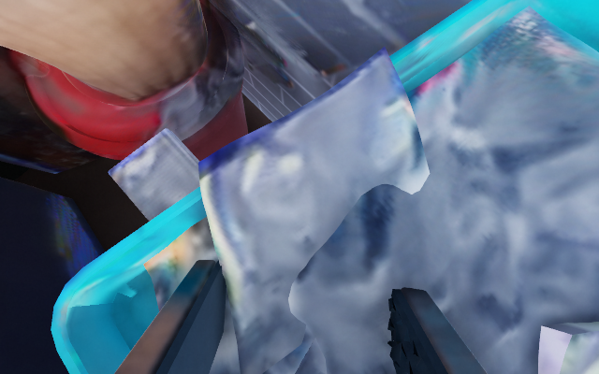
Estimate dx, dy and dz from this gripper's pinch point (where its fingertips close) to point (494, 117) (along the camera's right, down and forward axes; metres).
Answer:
(0.066, -0.056, 0.005)

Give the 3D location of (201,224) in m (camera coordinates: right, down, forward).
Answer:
(-0.033, 0.013, 0.082)

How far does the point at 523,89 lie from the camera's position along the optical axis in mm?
83

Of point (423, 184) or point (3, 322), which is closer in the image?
point (423, 184)

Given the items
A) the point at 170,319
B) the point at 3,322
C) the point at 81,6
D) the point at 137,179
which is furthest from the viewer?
the point at 3,322

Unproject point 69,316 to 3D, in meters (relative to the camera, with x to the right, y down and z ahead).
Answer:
(-0.062, 0.035, 0.066)

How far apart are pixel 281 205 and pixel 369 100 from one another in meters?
0.04

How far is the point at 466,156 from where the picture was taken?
3.21 inches

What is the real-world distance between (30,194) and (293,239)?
0.80m

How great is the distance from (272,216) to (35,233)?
71.2cm

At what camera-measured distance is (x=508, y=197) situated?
7.3 cm

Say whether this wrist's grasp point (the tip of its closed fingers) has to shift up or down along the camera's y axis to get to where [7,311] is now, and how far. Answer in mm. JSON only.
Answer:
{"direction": "down", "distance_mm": 164}

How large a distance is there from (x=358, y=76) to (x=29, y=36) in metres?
0.35

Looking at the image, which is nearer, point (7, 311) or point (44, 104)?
point (7, 311)

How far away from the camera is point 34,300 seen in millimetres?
430

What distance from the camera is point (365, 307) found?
0.07 m

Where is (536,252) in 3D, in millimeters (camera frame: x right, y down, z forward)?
(65, 18, 68)

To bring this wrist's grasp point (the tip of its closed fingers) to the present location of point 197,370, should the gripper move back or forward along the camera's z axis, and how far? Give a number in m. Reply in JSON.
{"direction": "back", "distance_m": 0.024}

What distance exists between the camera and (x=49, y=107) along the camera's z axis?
433 millimetres

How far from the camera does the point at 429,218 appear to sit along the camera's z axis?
0.231 ft

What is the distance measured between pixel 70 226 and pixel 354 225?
81.5 cm

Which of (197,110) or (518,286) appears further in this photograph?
(197,110)

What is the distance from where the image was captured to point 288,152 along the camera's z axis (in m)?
0.07

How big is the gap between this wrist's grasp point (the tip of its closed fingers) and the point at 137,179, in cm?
9.9

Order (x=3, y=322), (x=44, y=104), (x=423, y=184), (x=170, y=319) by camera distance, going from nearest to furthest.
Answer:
(x=170, y=319) < (x=423, y=184) < (x=3, y=322) < (x=44, y=104)

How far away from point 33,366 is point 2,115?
0.45 metres

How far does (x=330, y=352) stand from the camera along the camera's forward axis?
0.07 meters
